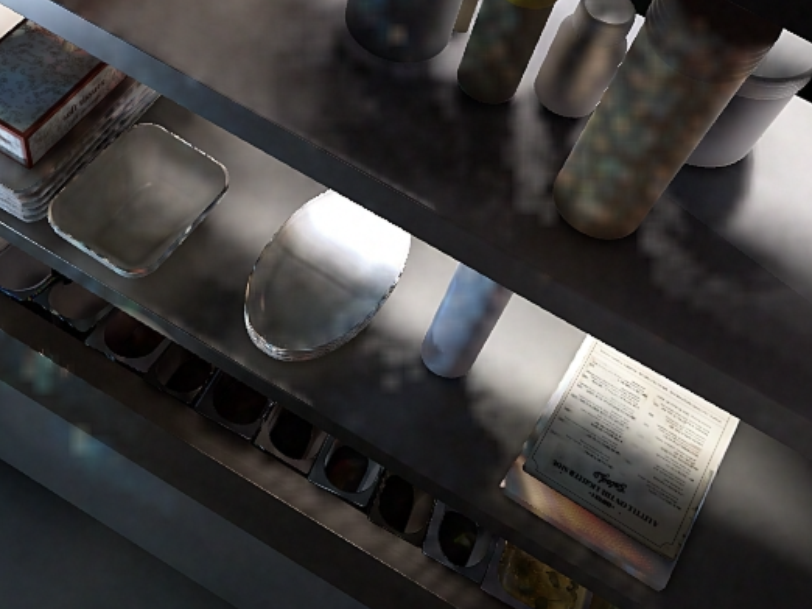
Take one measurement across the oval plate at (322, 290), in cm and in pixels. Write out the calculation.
Actual size ~ 15.0 cm
Edges: (264, 248), (374, 309)
Apparent size = sqrt((374 - 264)**2 + (309 - 248)**2) = 126 px
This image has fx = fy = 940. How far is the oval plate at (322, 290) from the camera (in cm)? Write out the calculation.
Depth = focal length * actual size / apparent size = 940 * 15.0 / 126 = 111.9 cm
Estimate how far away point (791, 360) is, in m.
0.696
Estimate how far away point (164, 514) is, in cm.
176.0
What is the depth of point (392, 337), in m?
1.128
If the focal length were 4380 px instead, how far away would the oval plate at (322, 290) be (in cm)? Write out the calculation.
Depth = focal length * actual size / apparent size = 4380 * 15.0 / 126 = 521.4 cm
